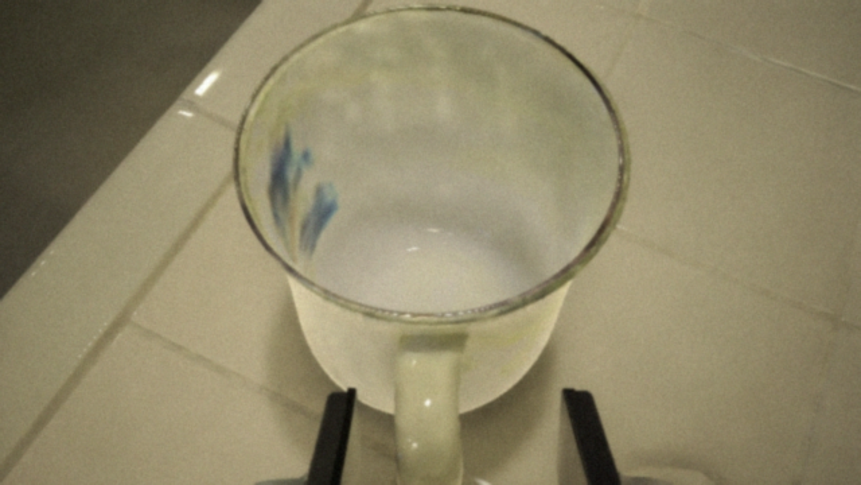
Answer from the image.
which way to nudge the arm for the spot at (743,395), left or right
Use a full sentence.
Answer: Relative to the end effector, the spot at (743,395) falls on the right.
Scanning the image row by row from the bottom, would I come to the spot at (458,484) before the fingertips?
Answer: Yes.
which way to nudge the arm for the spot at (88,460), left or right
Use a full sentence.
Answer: Relative to the end effector, the spot at (88,460) falls on the left.
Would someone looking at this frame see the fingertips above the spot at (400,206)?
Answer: No.
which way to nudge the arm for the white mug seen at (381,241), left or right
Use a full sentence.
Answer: Relative to the end effector, the white mug seen at (381,241) falls on the left.
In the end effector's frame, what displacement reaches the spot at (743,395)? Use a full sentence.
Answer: The hand-frame displacement from the fingertips to the spot at (743,395) is 9.7 centimetres right, 4.0 centimetres down and 6.7 centimetres forward.
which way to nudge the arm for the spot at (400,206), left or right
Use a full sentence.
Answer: Relative to the end effector, the spot at (400,206) falls on the left.
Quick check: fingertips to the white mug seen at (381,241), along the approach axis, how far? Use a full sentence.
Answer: Projected onto the approach axis, the distance from the fingertips to the white mug seen at (381,241) comes to 10.3 centimetres.
